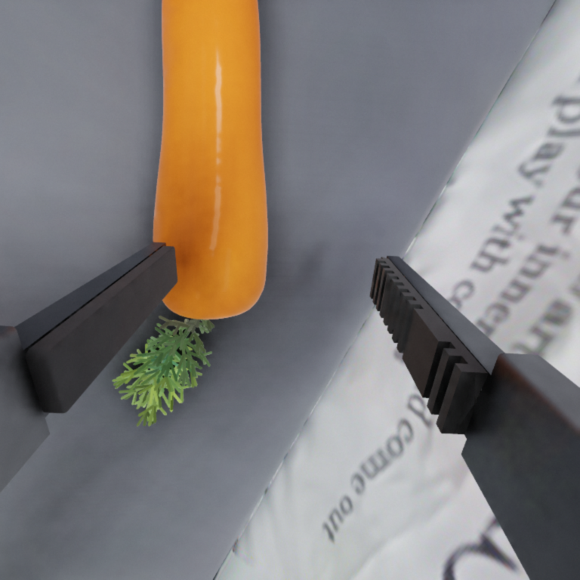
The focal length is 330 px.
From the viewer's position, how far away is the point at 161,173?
0.109 m

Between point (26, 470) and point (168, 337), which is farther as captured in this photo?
point (26, 470)

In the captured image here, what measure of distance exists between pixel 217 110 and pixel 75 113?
57mm

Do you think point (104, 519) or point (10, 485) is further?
point (104, 519)

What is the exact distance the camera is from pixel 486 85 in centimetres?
15.3

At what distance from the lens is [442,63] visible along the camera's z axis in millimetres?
144

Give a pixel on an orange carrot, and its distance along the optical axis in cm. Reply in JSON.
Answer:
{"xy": [220, 170], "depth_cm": 10.3}

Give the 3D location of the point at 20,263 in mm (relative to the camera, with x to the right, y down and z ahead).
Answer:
(-107, -11, 129)

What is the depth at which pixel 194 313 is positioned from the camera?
0.115 metres

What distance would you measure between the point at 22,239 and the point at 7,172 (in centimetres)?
2.5

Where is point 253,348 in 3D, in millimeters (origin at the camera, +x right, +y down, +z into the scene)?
(-20, 31, 173)

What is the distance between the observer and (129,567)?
0.692 ft

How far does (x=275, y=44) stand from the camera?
0.124 m

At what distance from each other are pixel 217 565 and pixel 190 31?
12.13 inches

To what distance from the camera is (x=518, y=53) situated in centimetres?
15.1

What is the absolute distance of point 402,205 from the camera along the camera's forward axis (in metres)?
0.165

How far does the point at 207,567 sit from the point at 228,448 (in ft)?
0.369

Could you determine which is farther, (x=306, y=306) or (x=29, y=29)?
(x=306, y=306)
